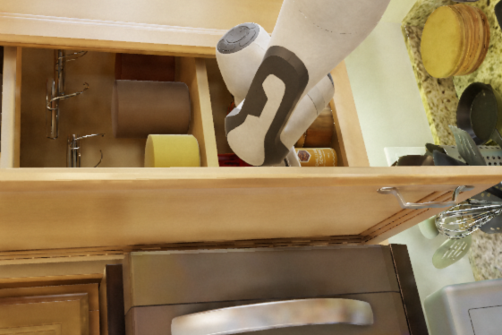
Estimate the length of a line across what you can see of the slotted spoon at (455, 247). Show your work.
Physical size ≈ 9.7 cm
Opposite edges: (432, 263), (471, 237)
Size in the image = sqrt((471 - 432)^2 + (263 - 237)^2) = 47 px
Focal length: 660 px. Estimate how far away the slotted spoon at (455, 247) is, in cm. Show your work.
Distance = focal length * physical size / size in the image = 660 * 9.7 / 47 = 136.2 cm
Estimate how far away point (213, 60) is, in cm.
154.1
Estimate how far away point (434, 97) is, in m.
1.69
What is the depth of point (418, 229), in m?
1.51
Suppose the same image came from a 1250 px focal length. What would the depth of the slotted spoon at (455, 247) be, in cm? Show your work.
Distance = focal length * physical size / size in the image = 1250 * 9.7 / 47 = 258.0 cm
